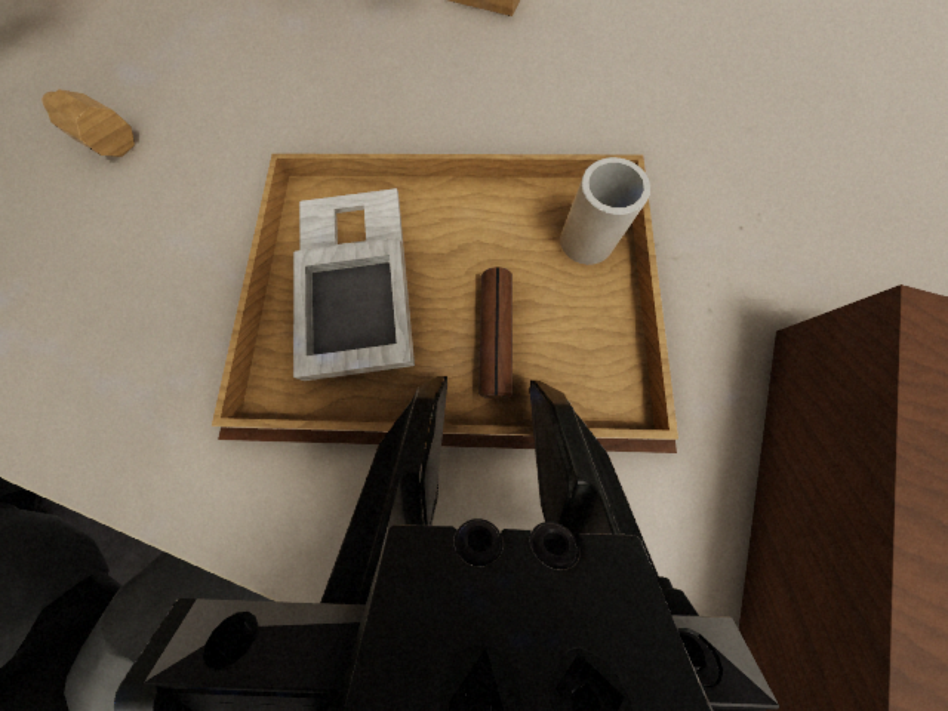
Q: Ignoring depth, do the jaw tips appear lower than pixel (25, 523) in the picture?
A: No.
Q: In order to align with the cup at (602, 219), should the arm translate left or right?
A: Compared with the jaws, the cup at (602, 219) is off to the right.
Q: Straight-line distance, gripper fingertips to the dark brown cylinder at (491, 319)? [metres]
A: From the end effector fingertips to the dark brown cylinder at (491, 319) it is 0.024 metres.
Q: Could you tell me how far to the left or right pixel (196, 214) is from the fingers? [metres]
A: The lateral offset of pixel (196, 214) from the gripper fingertips is 0.145 metres to the left.
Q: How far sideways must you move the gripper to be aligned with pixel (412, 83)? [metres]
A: The arm's lateral step to align the jaws with pixel (412, 83) is 0.042 metres to the left.
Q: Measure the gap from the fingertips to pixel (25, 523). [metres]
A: The distance separating pixel (25, 523) from the fingertips is 0.347 metres.
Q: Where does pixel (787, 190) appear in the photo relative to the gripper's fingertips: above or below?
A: In the photo, pixel (787, 190) is above the gripper's fingertips.
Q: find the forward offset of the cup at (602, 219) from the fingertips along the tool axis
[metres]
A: The approach depth from the fingertips to the cup at (602, 219) is about 0.026 metres.
